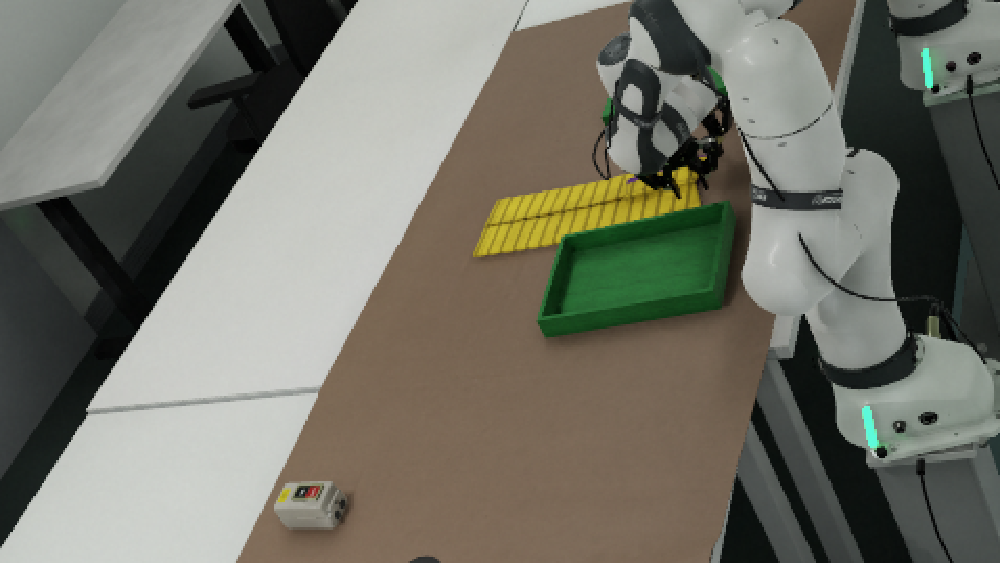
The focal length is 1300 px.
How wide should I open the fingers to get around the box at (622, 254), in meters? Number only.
0.30

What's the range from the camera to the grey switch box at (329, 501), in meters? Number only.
2.04

